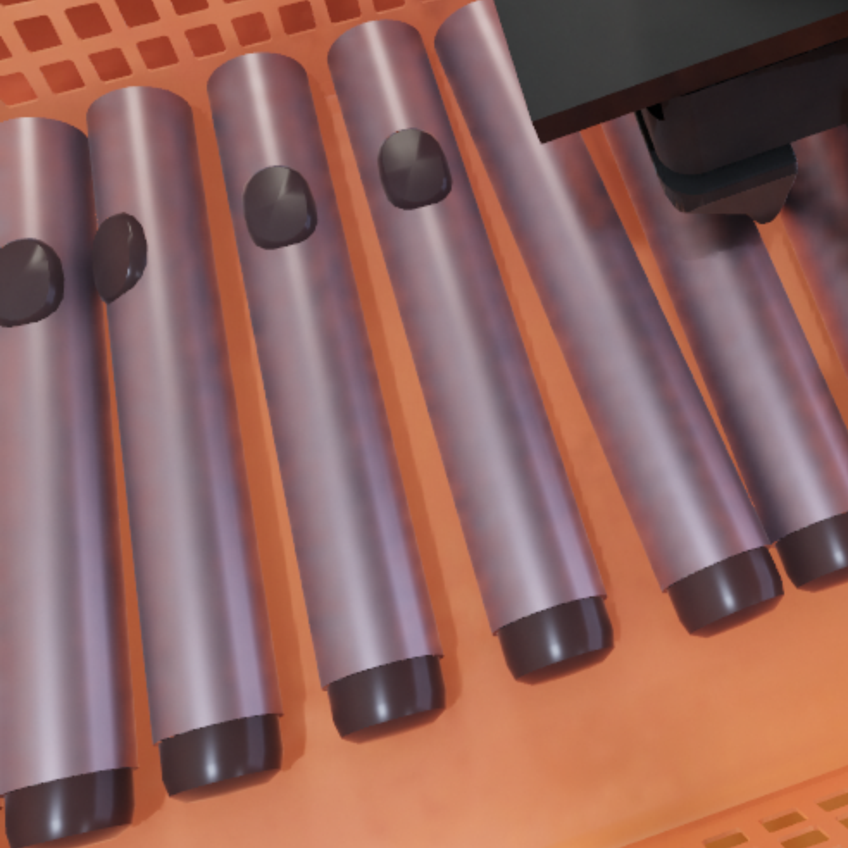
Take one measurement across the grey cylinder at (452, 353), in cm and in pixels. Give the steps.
True size ≈ 2.2 cm
Opposite edges: (415, 366), (520, 331)
Size in pixels = √((520 − 415)² + (366 − 331)²) = 111 px
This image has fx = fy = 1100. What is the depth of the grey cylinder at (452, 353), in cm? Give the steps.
Depth = focal length × true size ÷ size in pixels = 1100 × 2.2 ÷ 111 = 21.8 cm
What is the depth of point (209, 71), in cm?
24.9
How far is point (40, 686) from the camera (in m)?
0.19
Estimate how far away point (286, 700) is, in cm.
21.3
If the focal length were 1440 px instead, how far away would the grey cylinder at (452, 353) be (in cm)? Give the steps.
Depth = focal length × true size ÷ size in pixels = 1440 × 2.2 ÷ 111 = 28.5 cm
